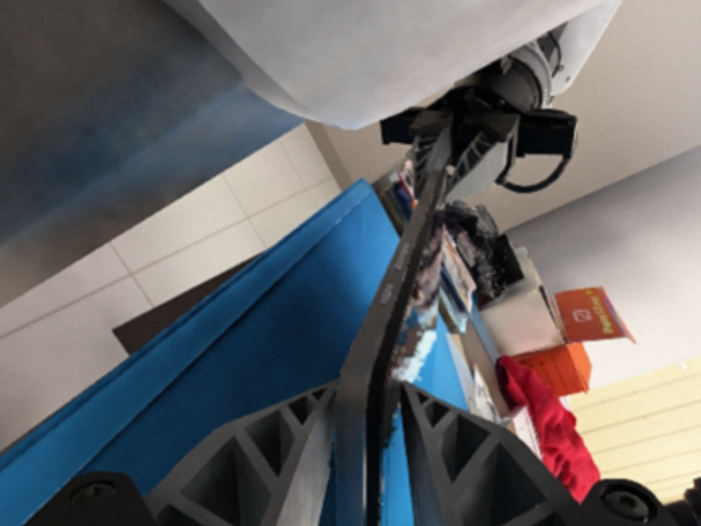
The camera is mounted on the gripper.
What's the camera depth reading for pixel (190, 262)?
That's 1.383 m.
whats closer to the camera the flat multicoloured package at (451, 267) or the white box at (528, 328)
The flat multicoloured package, it seems.
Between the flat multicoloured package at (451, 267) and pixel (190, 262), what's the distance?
Straight line: 1.043 m.
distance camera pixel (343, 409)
Maybe 0.087 m.
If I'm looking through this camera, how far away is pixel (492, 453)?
Maybe 0.072 m.
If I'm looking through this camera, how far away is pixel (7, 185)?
The depth is 0.083 m.
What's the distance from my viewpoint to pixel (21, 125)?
Close to 0.076 m.
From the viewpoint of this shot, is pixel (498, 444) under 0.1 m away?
Yes
